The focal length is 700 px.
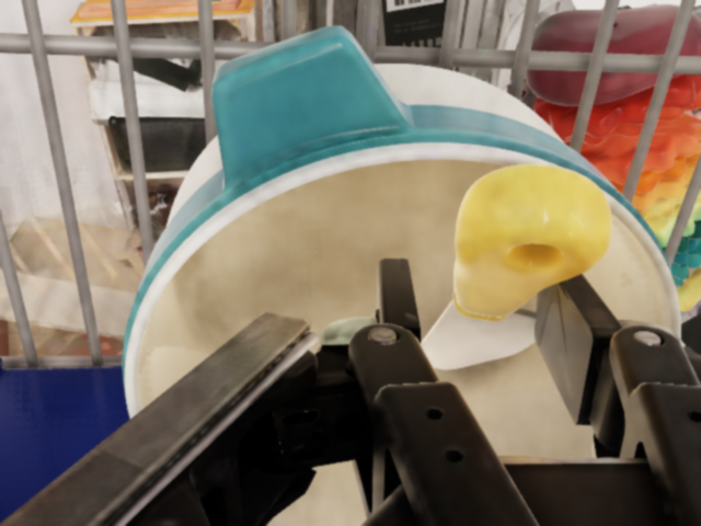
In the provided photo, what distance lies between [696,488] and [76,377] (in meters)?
0.178

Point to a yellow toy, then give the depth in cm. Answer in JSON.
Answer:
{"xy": [507, 242], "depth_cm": 12.0}

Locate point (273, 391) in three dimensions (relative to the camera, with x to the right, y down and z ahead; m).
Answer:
(-0.012, 0.020, 0.111)

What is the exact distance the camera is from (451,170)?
19.1 centimetres

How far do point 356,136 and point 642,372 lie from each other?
0.207 feet

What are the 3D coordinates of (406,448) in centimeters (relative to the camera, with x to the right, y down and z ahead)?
(0.7, 2.3, 8.8)

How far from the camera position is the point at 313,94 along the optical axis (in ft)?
0.402

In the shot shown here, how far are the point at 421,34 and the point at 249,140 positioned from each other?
0.552 meters

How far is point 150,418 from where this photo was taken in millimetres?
93

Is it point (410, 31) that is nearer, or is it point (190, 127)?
point (190, 127)

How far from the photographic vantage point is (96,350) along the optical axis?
219mm

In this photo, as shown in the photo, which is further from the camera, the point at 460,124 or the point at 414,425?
the point at 460,124

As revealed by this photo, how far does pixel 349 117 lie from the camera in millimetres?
126

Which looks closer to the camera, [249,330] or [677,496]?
[677,496]

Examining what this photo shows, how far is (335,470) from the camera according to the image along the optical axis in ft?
0.694

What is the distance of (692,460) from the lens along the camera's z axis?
8.6cm

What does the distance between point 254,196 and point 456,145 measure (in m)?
0.037

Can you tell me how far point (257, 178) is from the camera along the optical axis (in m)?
0.128
